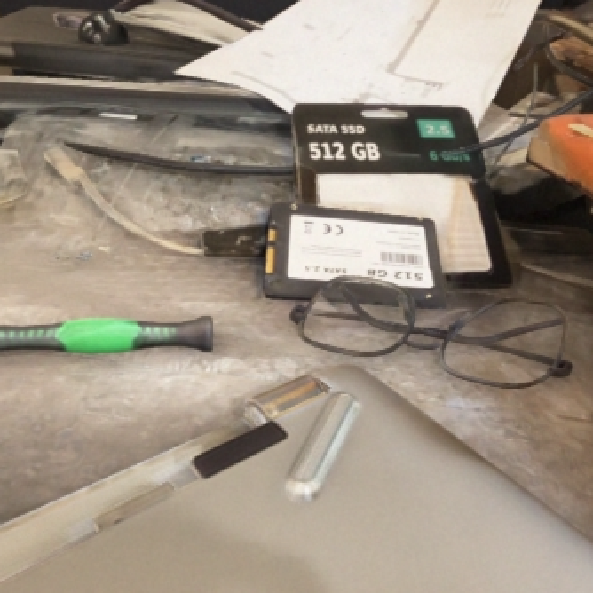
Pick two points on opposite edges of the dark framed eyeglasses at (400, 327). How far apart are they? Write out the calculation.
True size ≈ 13.3 cm
Endpoints: (289, 313), (564, 349)
Size in pixels = √((564 - 289)² + (349 - 313)²) = 277 px
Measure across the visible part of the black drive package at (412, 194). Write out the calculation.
True size ≈ 12.9 cm
Endpoints: (294, 194), (491, 194)
Size in pixels = 491 - 294 = 197 px
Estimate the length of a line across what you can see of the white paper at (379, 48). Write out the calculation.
True size ≈ 25.9 cm
Endpoints: (186, 75), (526, 29)
Size in pixels = √((526 - 186)² + (75 - 29)²) = 343 px
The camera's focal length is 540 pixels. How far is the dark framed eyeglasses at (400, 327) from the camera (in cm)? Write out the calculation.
Depth = focal length · true size / size in pixels = 540 · 13.3 / 277 = 25.9 cm
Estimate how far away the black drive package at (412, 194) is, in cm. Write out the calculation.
Depth = focal length · true size / size in pixels = 540 · 12.9 / 197 = 35.4 cm
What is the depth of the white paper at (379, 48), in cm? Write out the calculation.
Depth = focal length · true size / size in pixels = 540 · 25.9 / 343 = 40.8 cm
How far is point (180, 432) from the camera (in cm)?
19.5
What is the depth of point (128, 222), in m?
0.301
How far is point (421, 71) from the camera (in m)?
0.428
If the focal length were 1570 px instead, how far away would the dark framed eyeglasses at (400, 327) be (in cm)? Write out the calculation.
Depth = focal length · true size / size in pixels = 1570 · 13.3 / 277 = 75.4 cm
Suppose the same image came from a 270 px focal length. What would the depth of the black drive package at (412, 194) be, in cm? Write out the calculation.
Depth = focal length · true size / size in pixels = 270 · 12.9 / 197 = 17.7 cm
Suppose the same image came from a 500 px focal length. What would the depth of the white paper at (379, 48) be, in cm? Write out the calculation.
Depth = focal length · true size / size in pixels = 500 · 25.9 / 343 = 37.8 cm
